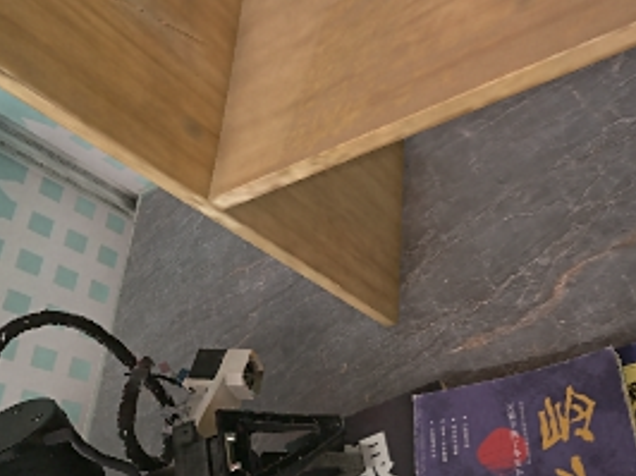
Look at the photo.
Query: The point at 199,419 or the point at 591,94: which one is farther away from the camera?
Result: Of the point at 199,419 and the point at 591,94, the more distant from the viewpoint is the point at 591,94.
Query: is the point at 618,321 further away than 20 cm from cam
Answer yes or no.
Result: yes
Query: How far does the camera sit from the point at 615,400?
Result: The point at 615,400 lies at roughly 30.5 cm from the camera.
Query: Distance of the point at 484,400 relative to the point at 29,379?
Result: The point at 484,400 lies at a distance from the point at 29,379 of about 63.4 cm.
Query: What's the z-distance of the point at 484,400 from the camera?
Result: From the lens, the point at 484,400 is about 36.4 cm away.
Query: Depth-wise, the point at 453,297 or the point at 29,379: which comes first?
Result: Between the point at 453,297 and the point at 29,379, the one more in the foreground is the point at 453,297.
